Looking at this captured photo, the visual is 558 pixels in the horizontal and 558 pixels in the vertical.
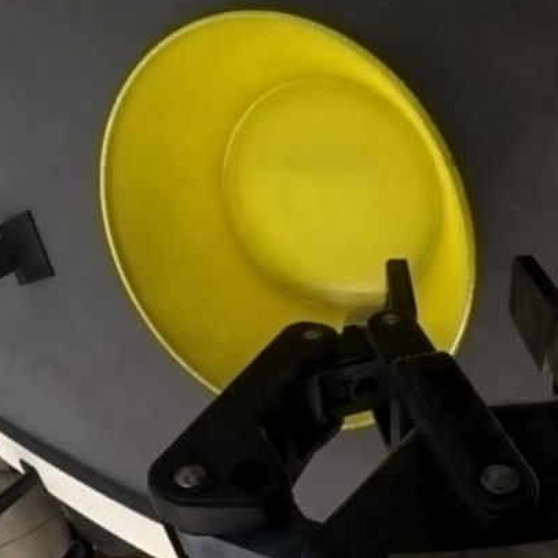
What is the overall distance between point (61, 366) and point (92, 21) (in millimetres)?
323

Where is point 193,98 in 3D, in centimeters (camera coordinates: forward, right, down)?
(23.6, -4.2, -8.2)

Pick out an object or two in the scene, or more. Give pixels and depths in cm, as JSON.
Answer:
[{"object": "small black stand", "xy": [26, 246], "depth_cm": 43.0}]

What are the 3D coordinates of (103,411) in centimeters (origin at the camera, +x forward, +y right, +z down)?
(48.0, -16.8, 12.4)

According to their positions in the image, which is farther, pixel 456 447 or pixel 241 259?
pixel 241 259

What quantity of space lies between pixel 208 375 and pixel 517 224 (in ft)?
0.536

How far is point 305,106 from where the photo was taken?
0.240 meters

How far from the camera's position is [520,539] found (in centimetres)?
6.4

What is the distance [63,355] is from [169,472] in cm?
43.6

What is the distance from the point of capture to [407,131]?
21.9 cm

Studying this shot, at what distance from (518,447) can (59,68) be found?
360 millimetres

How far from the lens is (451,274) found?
7.61 inches

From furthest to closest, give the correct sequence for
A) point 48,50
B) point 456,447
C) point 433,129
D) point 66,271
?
1. point 66,271
2. point 48,50
3. point 433,129
4. point 456,447

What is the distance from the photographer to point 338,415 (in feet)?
0.406

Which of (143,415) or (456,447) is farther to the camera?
(143,415)

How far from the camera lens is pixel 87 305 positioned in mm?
417

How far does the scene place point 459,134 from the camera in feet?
0.692

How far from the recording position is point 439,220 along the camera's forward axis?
0.227 metres
